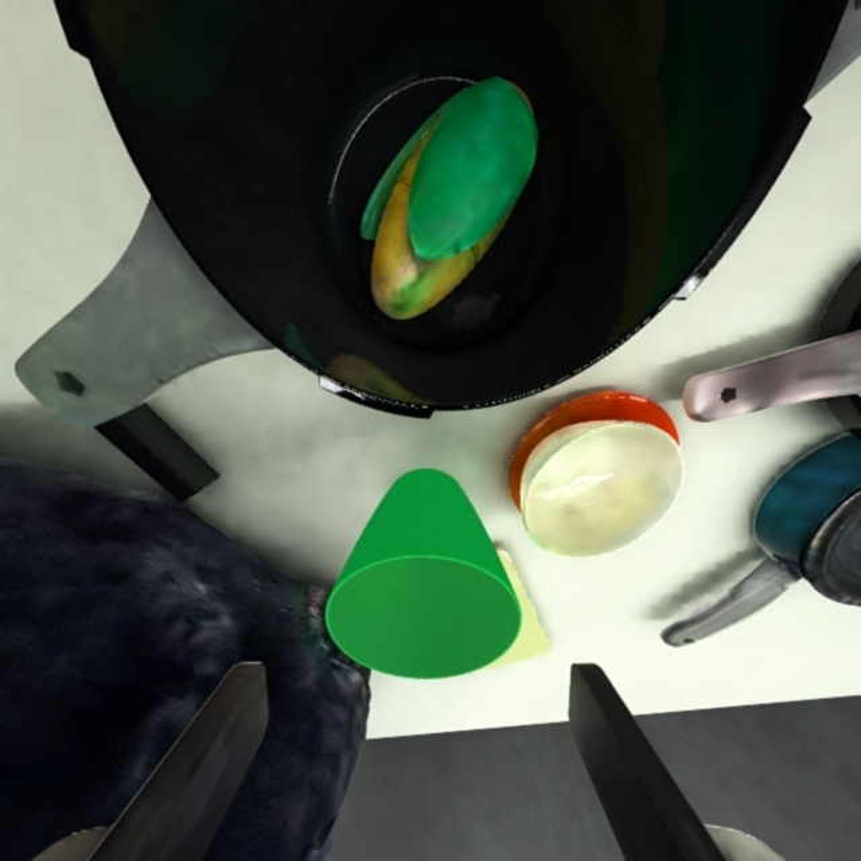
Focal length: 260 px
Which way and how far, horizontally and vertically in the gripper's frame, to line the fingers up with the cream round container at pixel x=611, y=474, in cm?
right 11.5 centimetres, then up 3.4 centimetres

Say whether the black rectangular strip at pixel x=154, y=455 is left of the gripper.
yes

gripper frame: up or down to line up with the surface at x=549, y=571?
down

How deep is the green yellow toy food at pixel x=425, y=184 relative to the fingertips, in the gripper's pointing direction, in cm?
1.0 centimetres

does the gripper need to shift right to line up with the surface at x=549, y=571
yes

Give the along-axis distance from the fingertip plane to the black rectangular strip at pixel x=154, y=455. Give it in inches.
2.5 inches

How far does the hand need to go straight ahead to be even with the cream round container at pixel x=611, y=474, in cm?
7.8 centimetres

